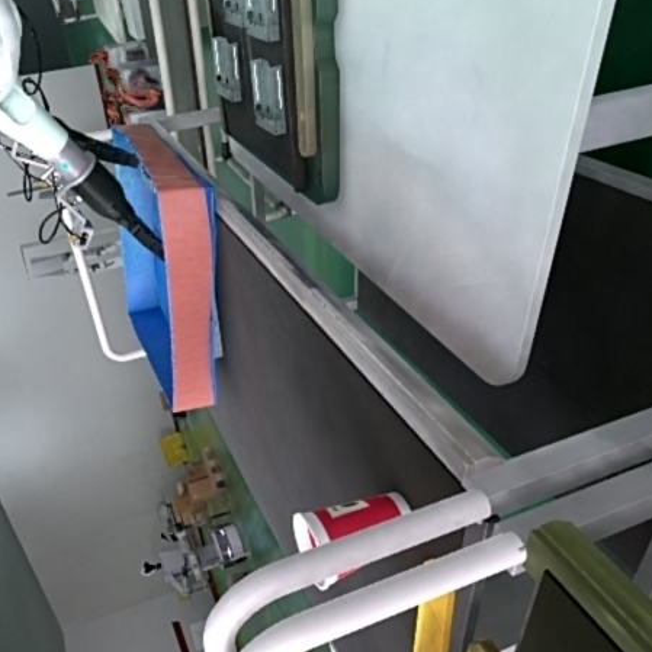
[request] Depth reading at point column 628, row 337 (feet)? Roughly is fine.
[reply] 4 ft
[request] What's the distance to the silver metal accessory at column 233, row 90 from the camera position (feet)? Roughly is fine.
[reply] 5 ft
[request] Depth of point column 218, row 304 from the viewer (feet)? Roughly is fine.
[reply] 4 ft
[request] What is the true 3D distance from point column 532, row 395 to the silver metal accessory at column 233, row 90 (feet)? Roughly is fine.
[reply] 3 ft
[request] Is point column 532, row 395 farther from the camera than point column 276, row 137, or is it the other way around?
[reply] Point column 532, row 395
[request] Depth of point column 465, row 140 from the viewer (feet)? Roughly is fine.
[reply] 3 ft
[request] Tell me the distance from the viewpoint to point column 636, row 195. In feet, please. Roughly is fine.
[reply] 4 ft
